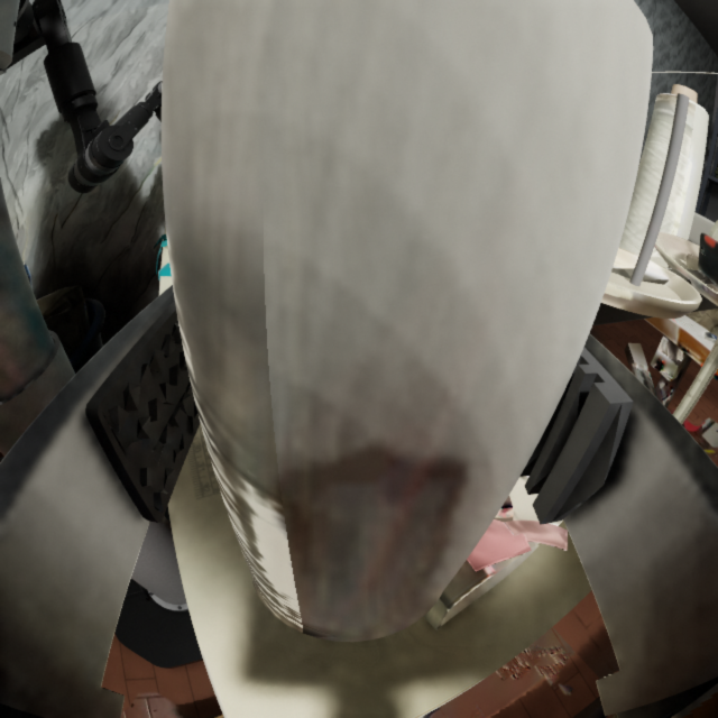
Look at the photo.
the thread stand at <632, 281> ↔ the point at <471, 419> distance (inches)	6.4
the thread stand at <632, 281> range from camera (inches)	5.4
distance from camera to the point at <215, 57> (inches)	0.7
